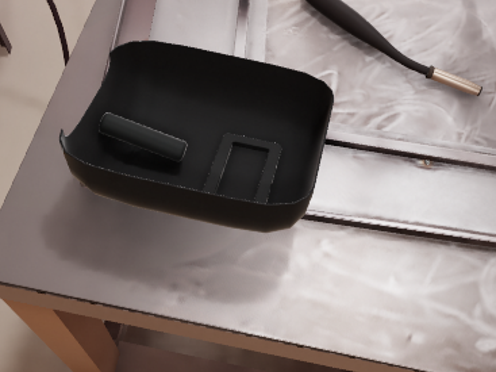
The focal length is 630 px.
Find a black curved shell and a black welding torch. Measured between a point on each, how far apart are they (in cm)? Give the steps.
Black curved shell: pixel (189, 148), depth ≈ 76.8 cm
Black welding torch: pixel (370, 35), depth ≈ 89.8 cm
Difference across the image ≈ 28.5 cm
Depth difference = 89.8 − 76.8 = 13.0 cm
Distance = √(difference across the image² + depth difference²) = √(28.5² + 13.0²) = 31.3 cm
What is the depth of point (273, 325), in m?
0.684
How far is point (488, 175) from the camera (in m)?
0.828
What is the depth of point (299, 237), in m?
0.744
